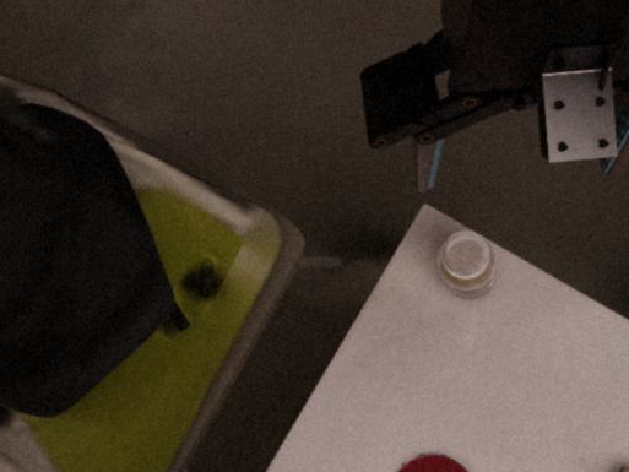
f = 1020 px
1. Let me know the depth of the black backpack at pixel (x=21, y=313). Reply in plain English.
In camera coordinates, the black backpack at pixel (x=21, y=313) has a depth of 4ft.
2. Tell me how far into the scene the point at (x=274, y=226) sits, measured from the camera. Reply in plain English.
The camera is separated from the point at (x=274, y=226) by 5ft.
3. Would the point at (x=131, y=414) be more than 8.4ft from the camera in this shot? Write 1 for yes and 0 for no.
0
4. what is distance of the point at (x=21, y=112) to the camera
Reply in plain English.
In camera coordinates, the point at (x=21, y=112) has a depth of 4ft.
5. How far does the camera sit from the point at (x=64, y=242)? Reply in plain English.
Looking through the camera, the point at (x=64, y=242) is about 4ft away.
